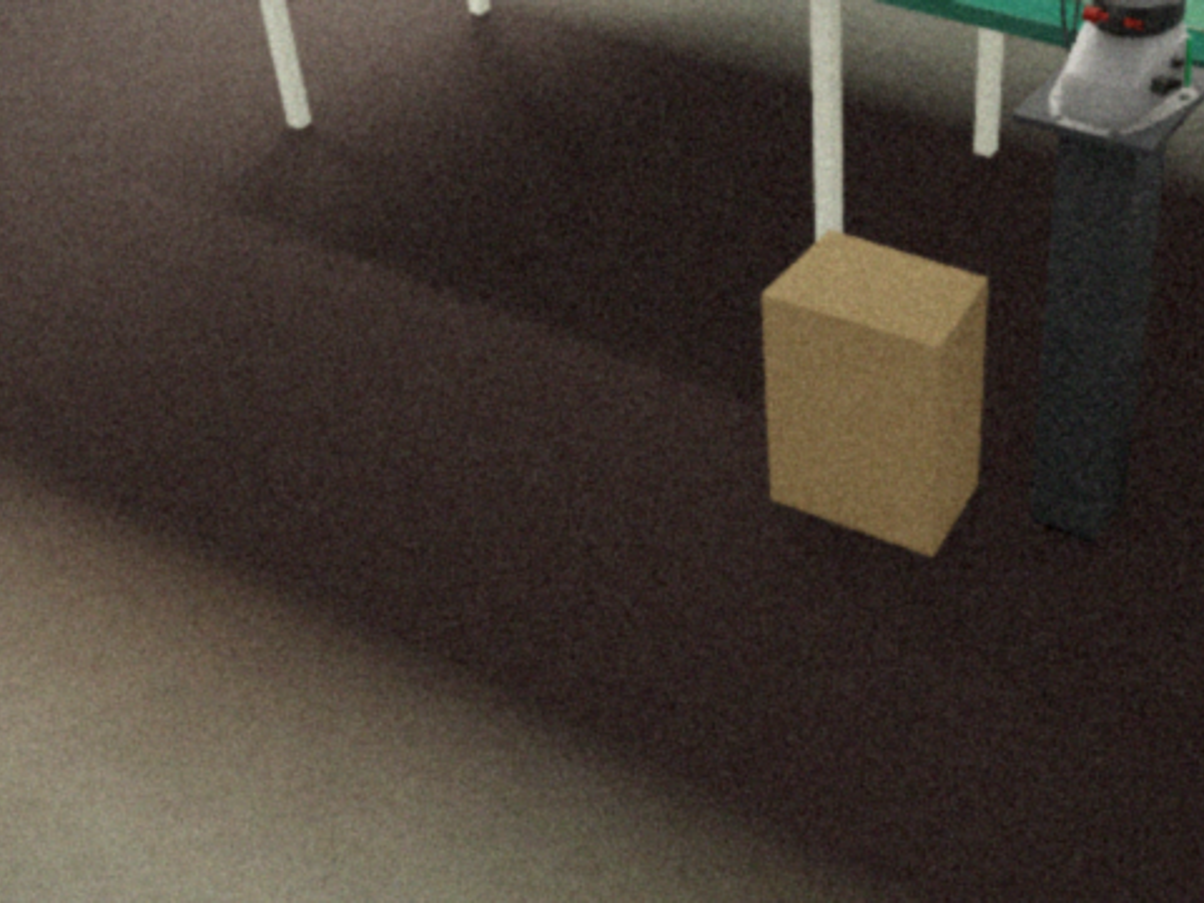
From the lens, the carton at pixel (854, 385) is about 2.70 metres away.
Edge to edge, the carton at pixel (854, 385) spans 0.33 metres.
